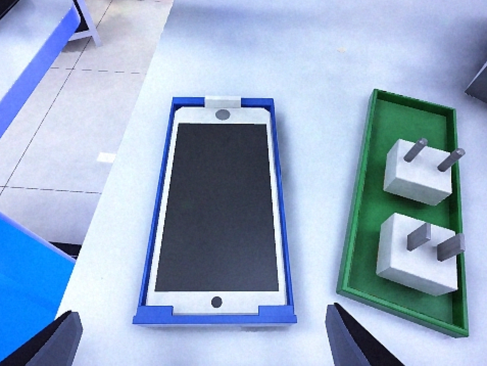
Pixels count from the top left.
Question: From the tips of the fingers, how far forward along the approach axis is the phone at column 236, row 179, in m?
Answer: 0.067 m

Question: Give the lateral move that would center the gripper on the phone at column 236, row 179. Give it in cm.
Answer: 1.1 cm right

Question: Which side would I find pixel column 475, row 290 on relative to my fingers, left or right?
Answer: right

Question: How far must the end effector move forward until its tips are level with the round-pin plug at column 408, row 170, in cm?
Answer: 5.8 cm

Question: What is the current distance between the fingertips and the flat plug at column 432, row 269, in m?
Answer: 0.090 m

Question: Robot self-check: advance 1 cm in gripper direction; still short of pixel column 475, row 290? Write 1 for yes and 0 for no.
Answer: 1

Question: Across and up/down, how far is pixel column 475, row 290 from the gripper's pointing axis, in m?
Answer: 0.121 m right; 0.021 m down

